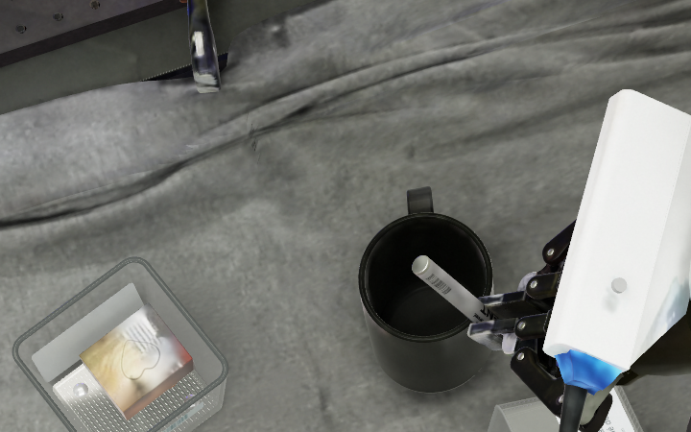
Input: The small block located at column 137, row 359 is how far from the camera in cm? Number only.
Output: 172
Input: What is the distance between the camera and the clear box located at column 203, row 393 in cm? Number only.
Output: 166
Input: Please verify whether the lens is less than 440 centimetres from point column 283, row 200. Write 1 for yes and 0 for no.
Output: 1
